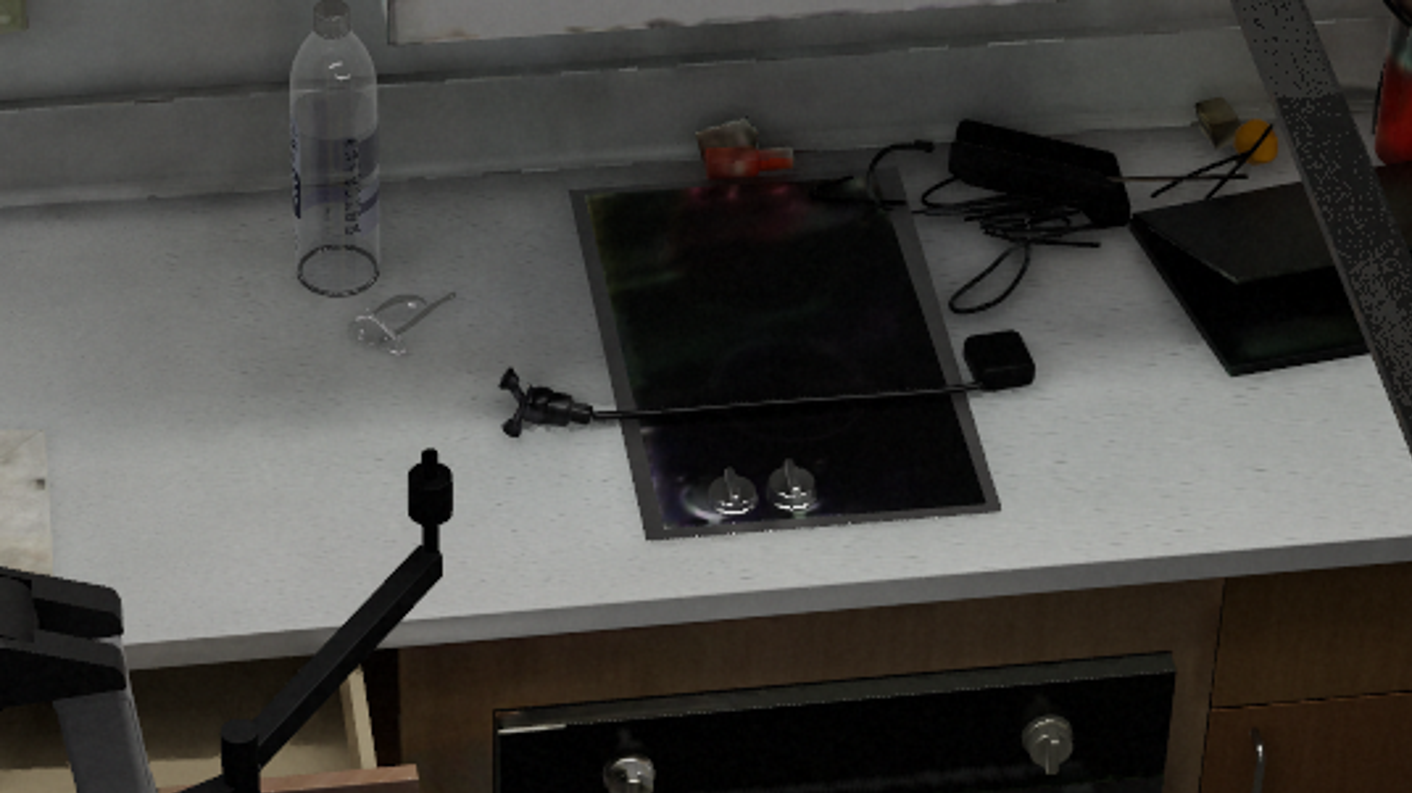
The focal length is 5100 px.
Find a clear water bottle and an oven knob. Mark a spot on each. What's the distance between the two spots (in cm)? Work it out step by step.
Clear water bottle: at (349, 175), depth ~ 451.7 cm
Oven knob: at (633, 786), depth ~ 440.3 cm
Difference in the image plane ~ 59.3 cm
Depth difference = 451.7 - 440.3 = 11.4 cm
Straight-line distance = sqrt(difference in the image plane**2 + depth difference**2) = sqrt(59.3**2 + 11.4**2) = 60.4 cm
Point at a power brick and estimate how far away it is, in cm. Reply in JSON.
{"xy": [1052, 162], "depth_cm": 474.9}
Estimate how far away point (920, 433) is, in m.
4.491
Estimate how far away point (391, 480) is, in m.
4.418
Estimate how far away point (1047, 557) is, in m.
4.380
